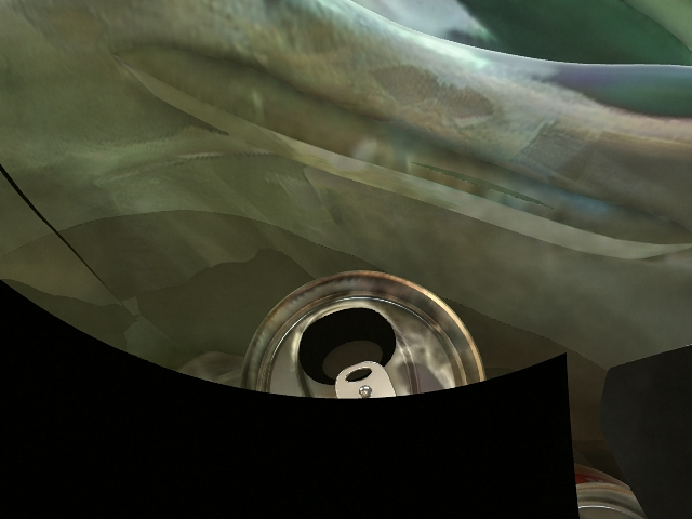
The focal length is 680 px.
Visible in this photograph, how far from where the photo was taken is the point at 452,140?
0.455 ft

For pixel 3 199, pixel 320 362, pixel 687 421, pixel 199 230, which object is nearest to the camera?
pixel 687 421

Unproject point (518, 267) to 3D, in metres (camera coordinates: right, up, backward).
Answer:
(0.043, -0.002, -0.169)

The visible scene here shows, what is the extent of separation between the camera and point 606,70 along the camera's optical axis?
0.415ft

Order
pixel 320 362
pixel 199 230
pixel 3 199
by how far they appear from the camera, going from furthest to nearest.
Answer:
pixel 199 230
pixel 3 199
pixel 320 362

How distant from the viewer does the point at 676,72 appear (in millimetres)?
123

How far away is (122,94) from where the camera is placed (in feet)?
0.516

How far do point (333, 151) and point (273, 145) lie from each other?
17mm

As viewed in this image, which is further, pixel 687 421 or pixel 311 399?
pixel 687 421

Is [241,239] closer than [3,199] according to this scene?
No

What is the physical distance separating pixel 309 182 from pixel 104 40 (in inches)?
2.29

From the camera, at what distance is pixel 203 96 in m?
0.144

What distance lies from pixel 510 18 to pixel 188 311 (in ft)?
0.505

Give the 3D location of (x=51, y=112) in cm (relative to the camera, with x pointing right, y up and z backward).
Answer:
(-6.9, 3.4, -15.9)

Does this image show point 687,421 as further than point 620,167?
No

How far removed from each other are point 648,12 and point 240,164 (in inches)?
4.59

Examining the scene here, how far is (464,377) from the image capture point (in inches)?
6.06

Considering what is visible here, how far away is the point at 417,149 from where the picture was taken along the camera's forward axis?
14.1cm

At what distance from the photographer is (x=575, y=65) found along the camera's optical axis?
0.130m

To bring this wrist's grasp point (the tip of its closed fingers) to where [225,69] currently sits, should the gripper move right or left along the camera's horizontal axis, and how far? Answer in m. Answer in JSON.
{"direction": "left", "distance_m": 0.032}

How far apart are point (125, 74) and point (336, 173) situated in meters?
0.052

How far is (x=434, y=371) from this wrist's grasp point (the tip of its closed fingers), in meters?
0.037

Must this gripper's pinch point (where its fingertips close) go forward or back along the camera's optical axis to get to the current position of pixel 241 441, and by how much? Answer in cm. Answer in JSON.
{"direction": "back", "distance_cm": 9.8}

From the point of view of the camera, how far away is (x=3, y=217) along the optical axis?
18.2cm

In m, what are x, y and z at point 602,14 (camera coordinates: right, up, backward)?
(0.070, 0.067, -0.186)

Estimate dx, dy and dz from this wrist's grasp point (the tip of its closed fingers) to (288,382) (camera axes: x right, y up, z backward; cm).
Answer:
(-2.0, -0.4, -3.3)

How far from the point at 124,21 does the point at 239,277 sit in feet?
0.362
